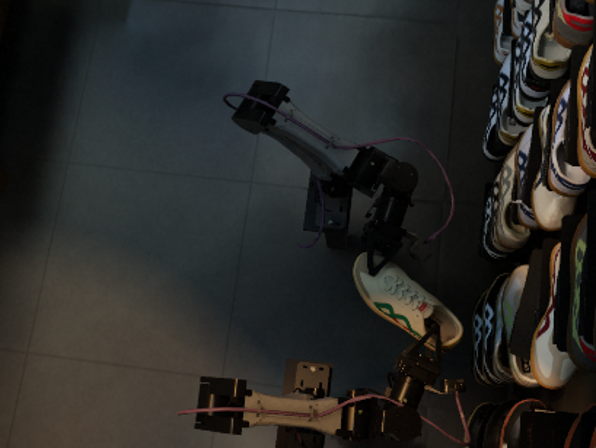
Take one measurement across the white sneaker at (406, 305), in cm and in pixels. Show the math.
Physical size ≈ 23.6 cm
Opposite edges: (355, 262), (454, 345)
Apparent size = sqrt((454 - 355)^2 + (345 - 262)^2) = 129 px
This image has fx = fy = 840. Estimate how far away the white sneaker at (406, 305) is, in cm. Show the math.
Depth = focal length * physical size / apparent size = 840 * 23.6 / 129 = 153.7 cm
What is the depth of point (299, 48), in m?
2.756
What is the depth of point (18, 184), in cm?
269.5
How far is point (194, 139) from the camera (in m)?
2.693
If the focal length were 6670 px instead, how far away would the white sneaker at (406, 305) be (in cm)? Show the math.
Depth = focal length * physical size / apparent size = 6670 * 23.6 / 129 = 1220.2 cm
